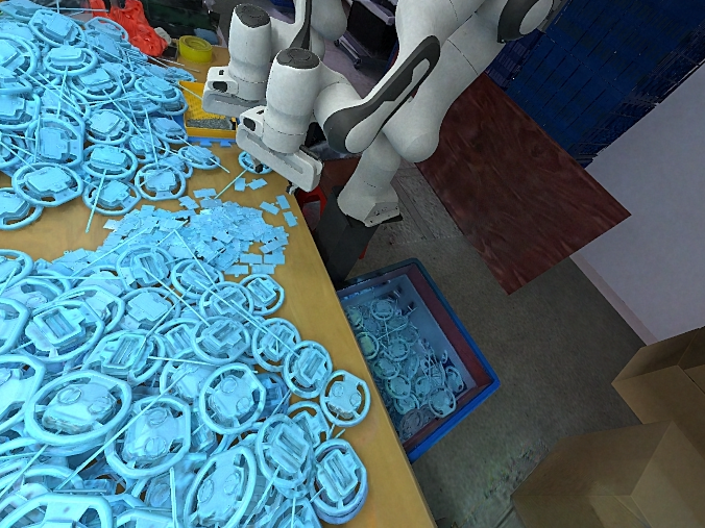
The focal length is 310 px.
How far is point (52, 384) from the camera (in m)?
0.421
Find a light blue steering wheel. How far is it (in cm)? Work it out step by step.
Pixel: (340, 403)
Edge pixels: (321, 407), (369, 398)
Size in pixels = √((369 - 321)² + (407 - 398)²) = 49 px
True size ≈ 10.4 cm
Distance = focal length · true size / size in pixels = 310 · 10.4 / 49 = 65.8 cm
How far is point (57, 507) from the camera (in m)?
0.335
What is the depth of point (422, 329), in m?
1.494
